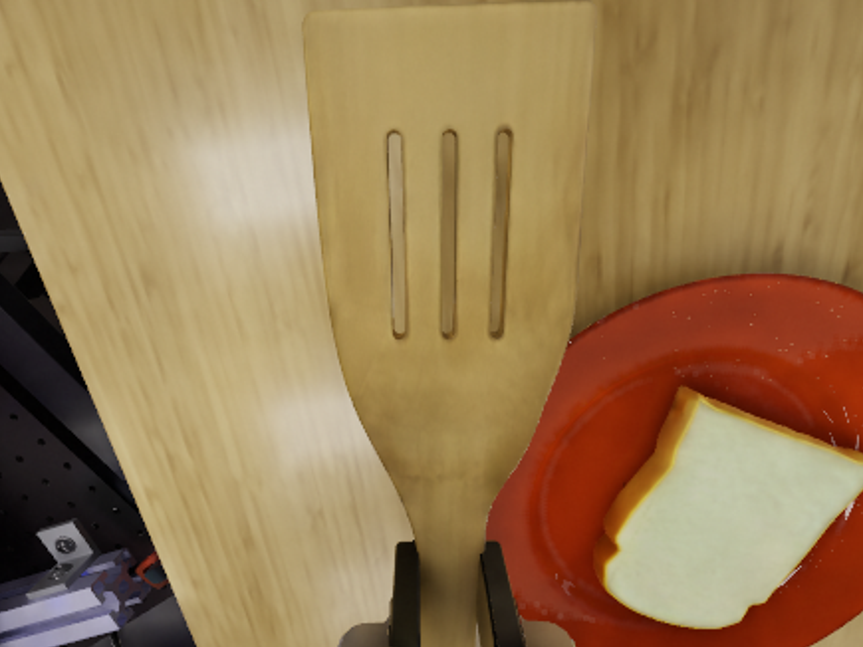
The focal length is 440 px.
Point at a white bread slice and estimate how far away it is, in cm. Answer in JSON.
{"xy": [679, 522], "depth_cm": 24.1}
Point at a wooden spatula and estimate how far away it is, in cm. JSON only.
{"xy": [534, 94], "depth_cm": 9.1}
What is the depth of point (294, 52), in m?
0.187
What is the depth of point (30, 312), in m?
0.333
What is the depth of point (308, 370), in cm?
23.5
